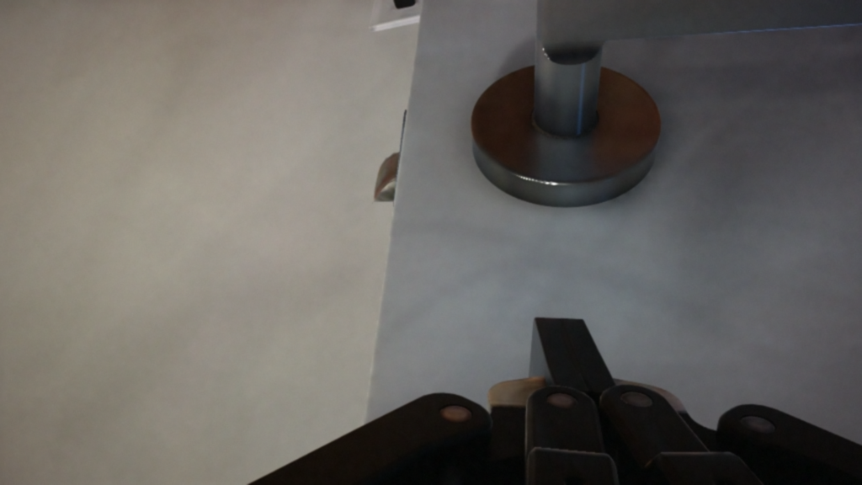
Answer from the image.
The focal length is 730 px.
Question: The surface at column 707, row 205 left of the gripper? (yes/no)
Answer: No.

Question: The surface at column 561, row 194 left of the gripper? (yes/no)
Answer: No.

Question: After going 2 inches forward, am I still short of the surface at column 561, row 194? (yes/no)
Answer: Yes.

Question: I need the approach-axis distance from the fingertips to the surface at column 560, row 11. Give it in inches. Leave out the unit.
Answer: 3.0

Question: How far must the end effector move forward until its tips are level with the surface at column 707, row 205 (inches)? Leave out the unit.
Answer: 3.1

